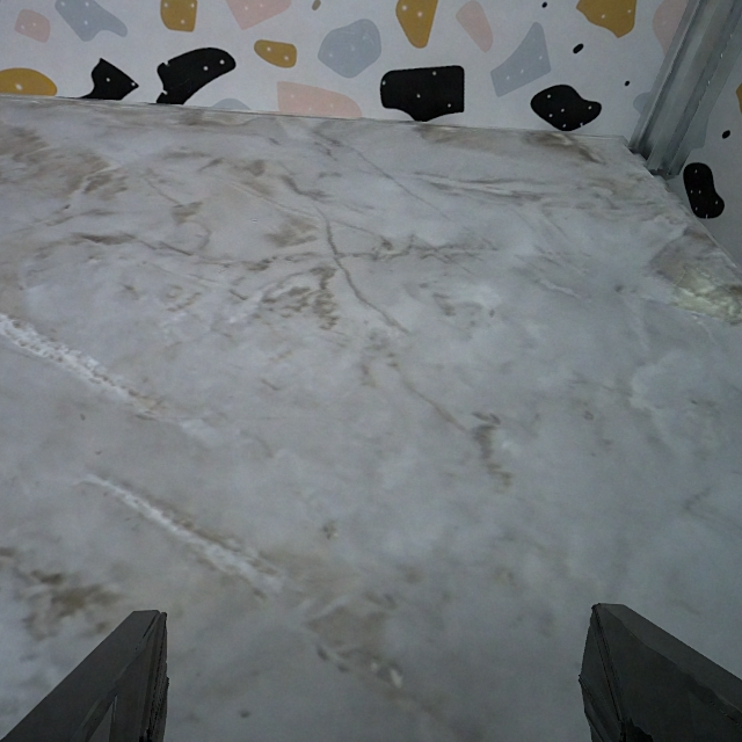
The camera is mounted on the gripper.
In the picture from the camera on the wrist, what's the up/down difference between point (377,147) and the gripper's direction line in mm? Spell it out.
seventeen millimetres up
In the picture from the camera on the wrist, what's the up/down difference between point (318,62) and the gripper's direction line in mm? Spell it out.
sixty millimetres up
how far from point (94,220) are the gripper tips right now
I need it in mm. Spell it out.
two hundred seventy-seven millimetres
Along the approach direction, how far is point (377,147) past the fingertips in mm? Spell it out.
three hundred sixty-three millimetres
right of the claw: point (377,147)? Yes or no?
yes
i need the depth for point (318,62)
I need it in mm. Spell it out.
four hundred seventy-five millimetres
